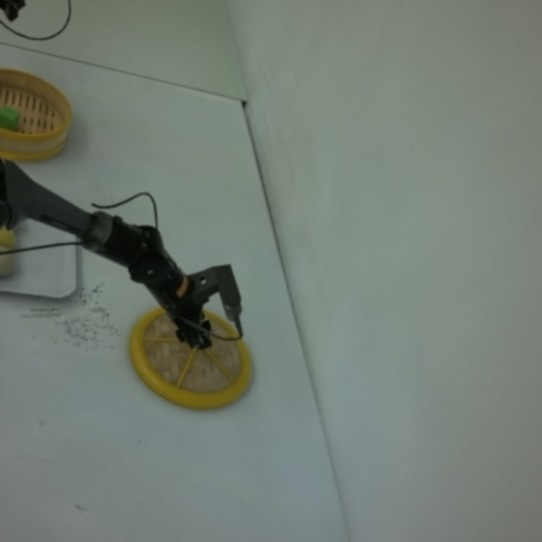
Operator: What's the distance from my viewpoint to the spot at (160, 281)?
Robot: 3.8 ft
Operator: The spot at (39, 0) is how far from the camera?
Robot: 6.5 ft
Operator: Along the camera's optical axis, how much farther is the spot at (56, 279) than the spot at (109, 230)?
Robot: 1.0 ft
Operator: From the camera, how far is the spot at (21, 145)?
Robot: 4.9 ft
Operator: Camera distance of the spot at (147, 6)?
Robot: 7.1 ft
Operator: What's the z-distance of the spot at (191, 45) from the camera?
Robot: 6.9 ft
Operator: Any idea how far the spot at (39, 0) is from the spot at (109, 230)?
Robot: 3.8 ft
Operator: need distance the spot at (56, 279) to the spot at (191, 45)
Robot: 3.2 ft
